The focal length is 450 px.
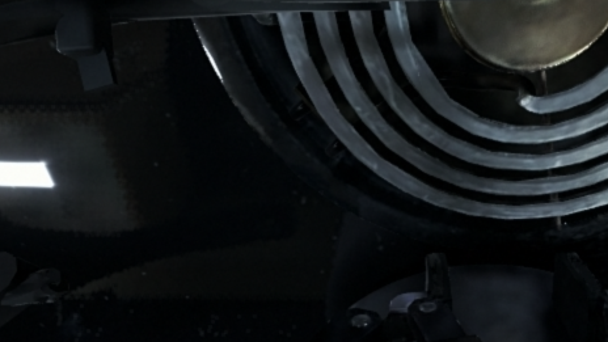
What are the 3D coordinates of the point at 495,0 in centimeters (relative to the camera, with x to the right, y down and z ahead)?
(6.4, -5.6, 14.1)

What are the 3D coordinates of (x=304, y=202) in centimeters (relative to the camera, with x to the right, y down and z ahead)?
(0.3, 1.5, 21.0)

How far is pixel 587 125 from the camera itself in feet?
0.49

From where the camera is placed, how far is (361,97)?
167 mm

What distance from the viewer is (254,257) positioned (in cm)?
23.2

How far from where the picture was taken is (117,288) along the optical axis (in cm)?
26.3

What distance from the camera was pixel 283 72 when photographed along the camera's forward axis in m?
0.19

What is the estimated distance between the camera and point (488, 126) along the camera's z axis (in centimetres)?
15.9

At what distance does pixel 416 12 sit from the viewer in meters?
0.19

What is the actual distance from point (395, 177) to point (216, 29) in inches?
3.30

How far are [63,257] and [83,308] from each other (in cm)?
3.6

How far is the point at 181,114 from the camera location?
20.3cm

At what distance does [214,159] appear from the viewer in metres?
0.21

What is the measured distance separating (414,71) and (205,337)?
195mm

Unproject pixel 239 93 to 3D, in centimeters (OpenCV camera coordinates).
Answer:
(-2.1, -2.9, 18.9)
